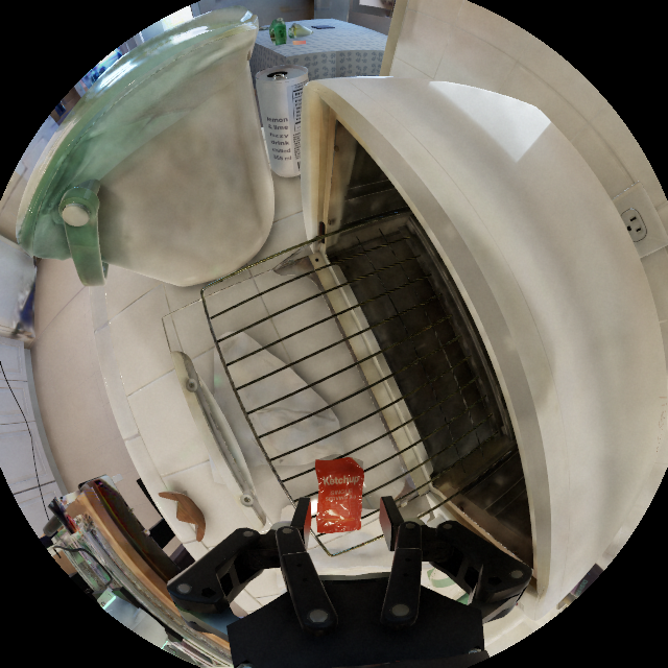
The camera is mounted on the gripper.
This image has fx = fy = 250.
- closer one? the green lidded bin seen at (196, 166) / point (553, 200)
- Point (553, 200) is in front.
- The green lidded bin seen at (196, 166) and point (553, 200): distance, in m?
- About 0.194 metres, straight-line.
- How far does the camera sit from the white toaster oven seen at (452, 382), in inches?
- Roughly 9.3 inches from the viewpoint.
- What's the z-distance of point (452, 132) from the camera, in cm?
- Somewhere near 7.0 centimetres.
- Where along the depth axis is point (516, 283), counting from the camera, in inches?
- 2.3 inches, roughly.
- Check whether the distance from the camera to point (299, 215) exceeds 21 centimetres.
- Yep
